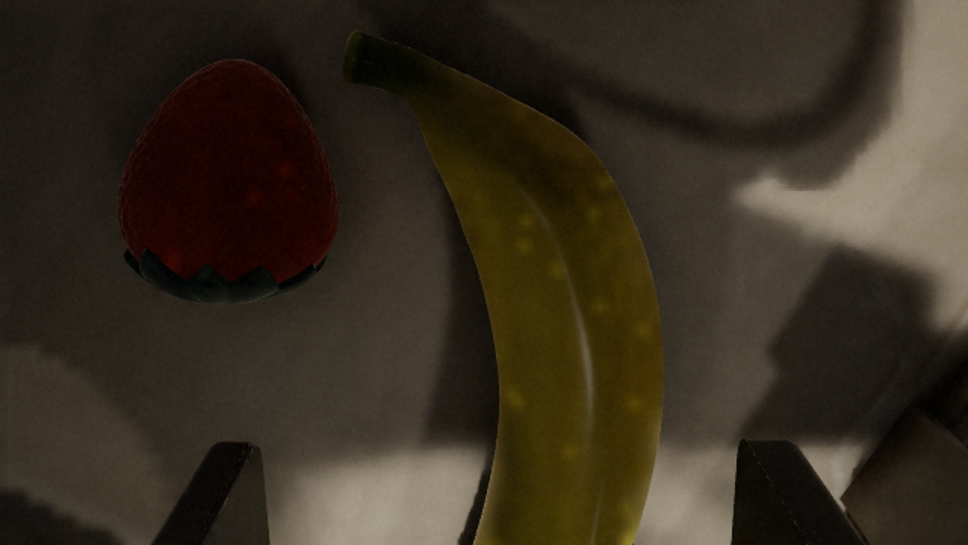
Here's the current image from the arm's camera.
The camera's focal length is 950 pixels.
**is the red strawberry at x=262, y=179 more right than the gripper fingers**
Nope.

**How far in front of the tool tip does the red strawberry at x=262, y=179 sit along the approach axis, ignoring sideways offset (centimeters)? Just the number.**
5.7

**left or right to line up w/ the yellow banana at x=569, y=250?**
right

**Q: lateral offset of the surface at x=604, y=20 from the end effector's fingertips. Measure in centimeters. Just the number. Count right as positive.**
+2.4

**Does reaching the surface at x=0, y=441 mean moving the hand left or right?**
left

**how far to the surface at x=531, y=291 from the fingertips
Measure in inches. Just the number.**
2.4

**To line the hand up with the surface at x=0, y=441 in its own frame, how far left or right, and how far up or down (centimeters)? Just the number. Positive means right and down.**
(-12.2, +3.8)

